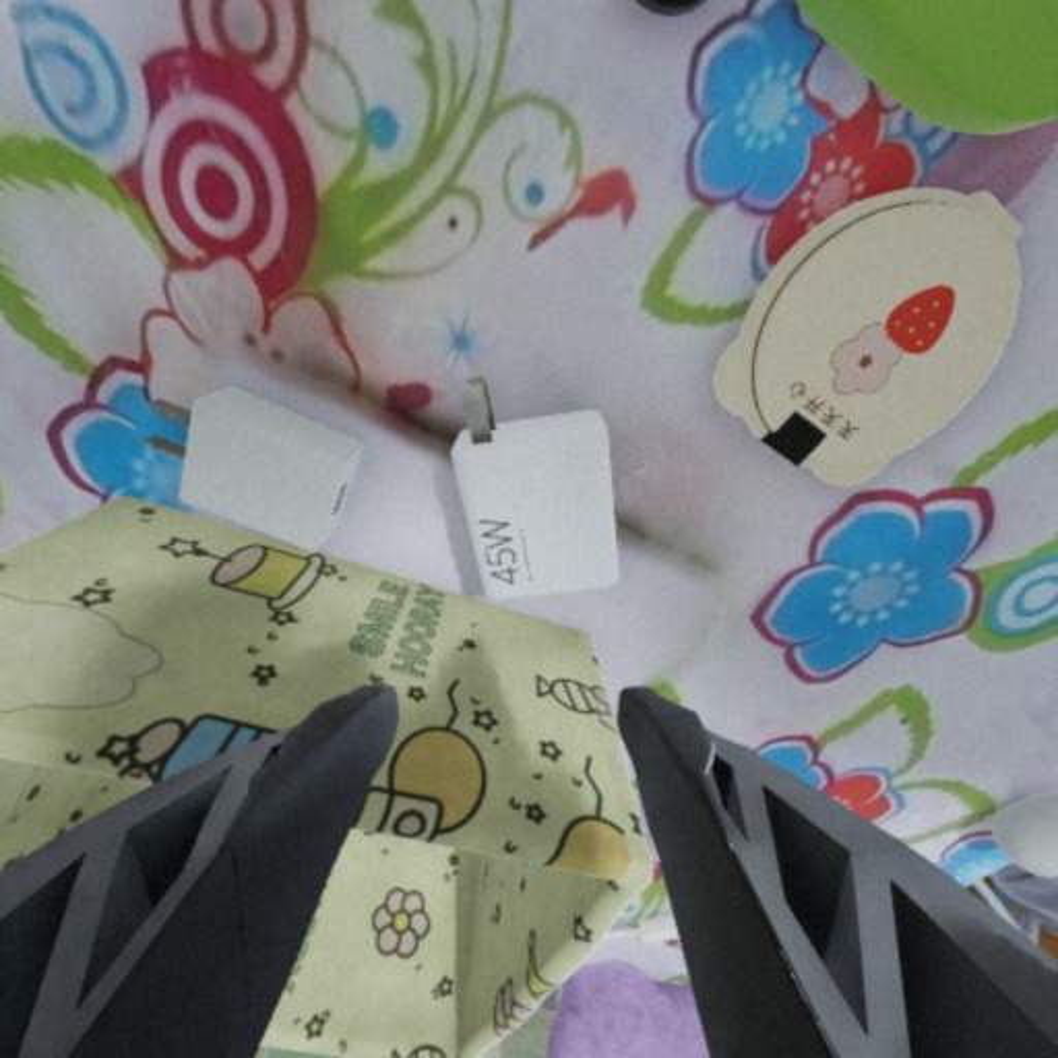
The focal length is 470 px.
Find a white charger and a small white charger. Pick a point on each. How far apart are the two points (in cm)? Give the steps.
White charger: pixel (534, 538), depth: about 15.1 cm
Small white charger: pixel (286, 472), depth: about 14.8 cm
Offset across the image: about 8.1 cm
Depth offset = 15.1 - 14.8 = 0.3 cm
Straight-line distance = sqrt(offset across the image^2 + depth offset^2) = sqrt(8.1^2 + 0.3^2) = 8.1 cm
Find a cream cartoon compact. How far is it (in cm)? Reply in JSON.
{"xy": [844, 344], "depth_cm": 13.9}
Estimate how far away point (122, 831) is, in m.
0.04
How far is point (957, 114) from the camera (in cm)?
11.2
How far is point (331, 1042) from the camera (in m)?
0.18
